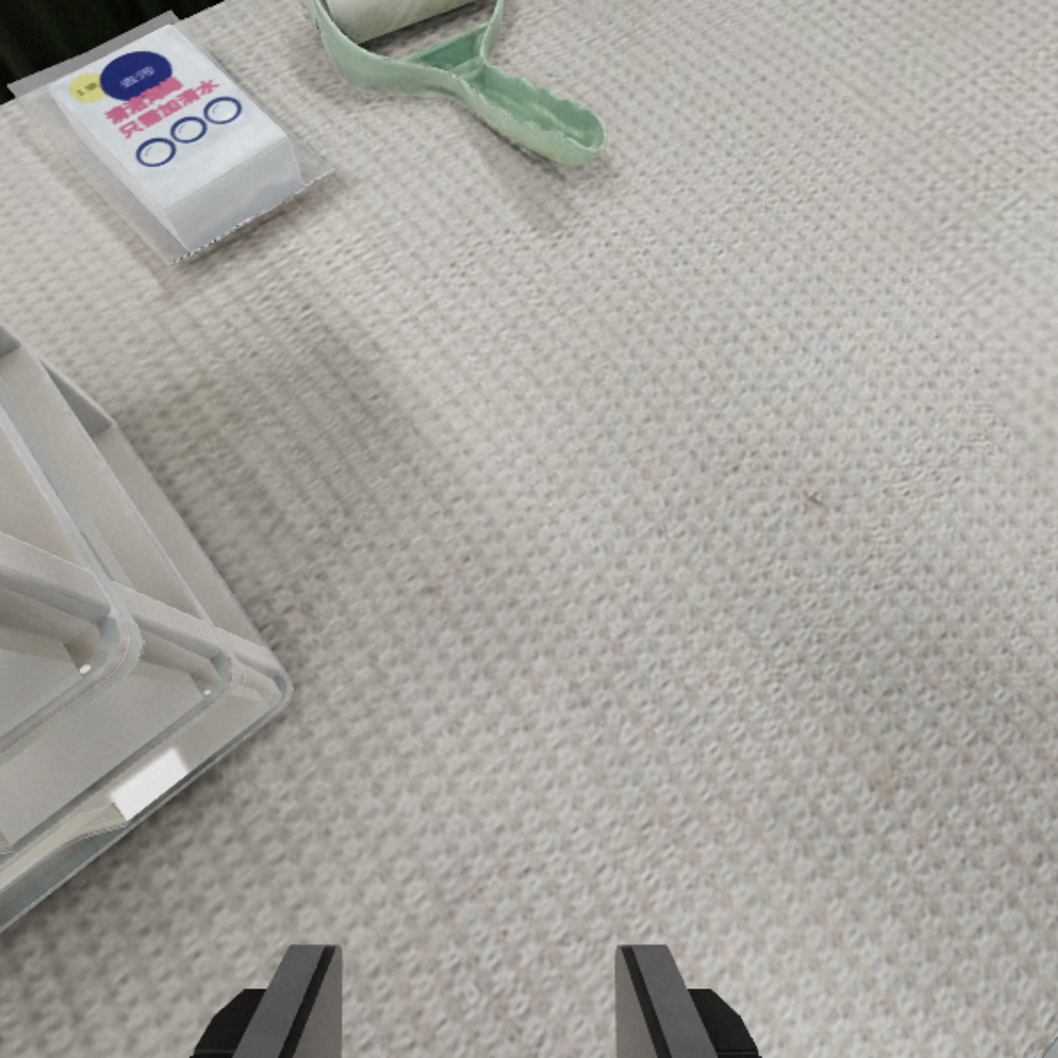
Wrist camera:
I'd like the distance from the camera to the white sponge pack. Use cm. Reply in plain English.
Relative to the camera, the white sponge pack sits at a depth of 32.6 cm.
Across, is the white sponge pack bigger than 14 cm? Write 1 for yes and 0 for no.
0
